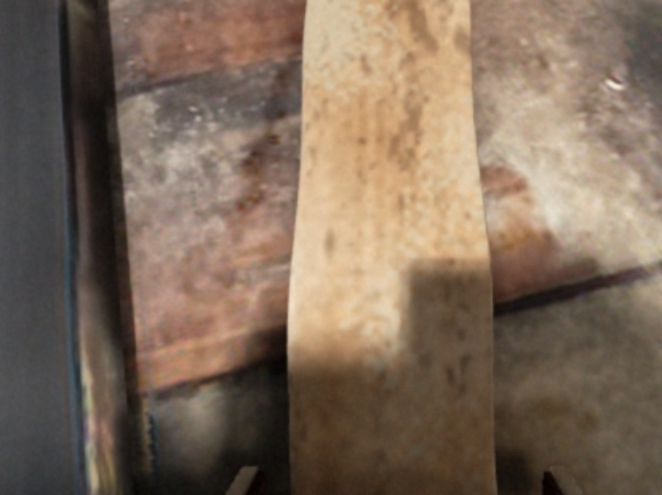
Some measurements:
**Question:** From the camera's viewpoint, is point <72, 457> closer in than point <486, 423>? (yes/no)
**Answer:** No

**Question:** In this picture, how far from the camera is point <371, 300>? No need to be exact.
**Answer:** 12cm

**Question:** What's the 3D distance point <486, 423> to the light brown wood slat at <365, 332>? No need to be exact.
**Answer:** 5cm

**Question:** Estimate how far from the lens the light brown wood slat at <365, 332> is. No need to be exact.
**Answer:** 12cm

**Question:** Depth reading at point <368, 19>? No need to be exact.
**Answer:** 13cm

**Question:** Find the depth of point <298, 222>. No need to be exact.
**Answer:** 13cm

